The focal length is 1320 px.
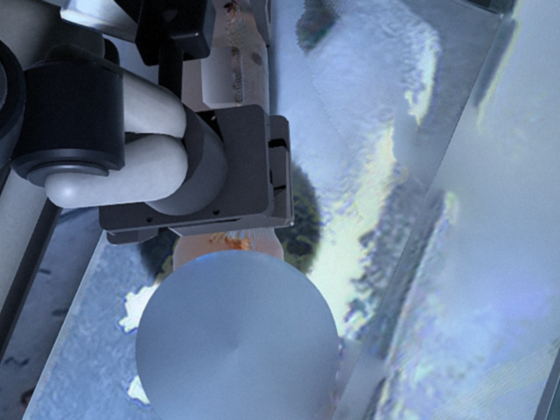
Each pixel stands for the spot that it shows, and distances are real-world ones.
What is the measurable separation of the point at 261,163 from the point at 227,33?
12.6 cm

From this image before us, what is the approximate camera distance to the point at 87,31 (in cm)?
152.2

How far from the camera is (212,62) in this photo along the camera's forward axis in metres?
0.83

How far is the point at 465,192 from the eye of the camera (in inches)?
35.28

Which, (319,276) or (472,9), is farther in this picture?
(472,9)

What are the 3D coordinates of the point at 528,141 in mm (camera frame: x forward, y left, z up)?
(908, -171, 47)

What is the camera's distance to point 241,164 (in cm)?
75.2

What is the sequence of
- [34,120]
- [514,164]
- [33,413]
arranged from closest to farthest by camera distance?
[34,120], [33,413], [514,164]

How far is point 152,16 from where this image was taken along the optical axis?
2.547ft

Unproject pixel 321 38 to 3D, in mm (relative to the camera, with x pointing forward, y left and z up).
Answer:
(918, -29, 119)

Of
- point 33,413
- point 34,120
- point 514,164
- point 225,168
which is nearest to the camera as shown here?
point 34,120

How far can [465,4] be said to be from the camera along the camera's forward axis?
0.93 metres

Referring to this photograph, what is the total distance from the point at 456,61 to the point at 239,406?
30.8 cm

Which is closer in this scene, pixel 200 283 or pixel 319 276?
pixel 200 283

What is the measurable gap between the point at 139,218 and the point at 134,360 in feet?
0.43

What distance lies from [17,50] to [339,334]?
30.28 inches

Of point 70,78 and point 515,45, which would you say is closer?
point 70,78

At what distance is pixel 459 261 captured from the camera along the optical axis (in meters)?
0.88

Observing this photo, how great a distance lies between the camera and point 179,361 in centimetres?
75.9

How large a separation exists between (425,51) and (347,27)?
0.06 m

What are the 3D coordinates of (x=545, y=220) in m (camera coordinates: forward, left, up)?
(0.894, -0.179, -0.007)

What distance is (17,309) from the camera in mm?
1530

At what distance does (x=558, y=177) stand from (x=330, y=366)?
0.791 feet
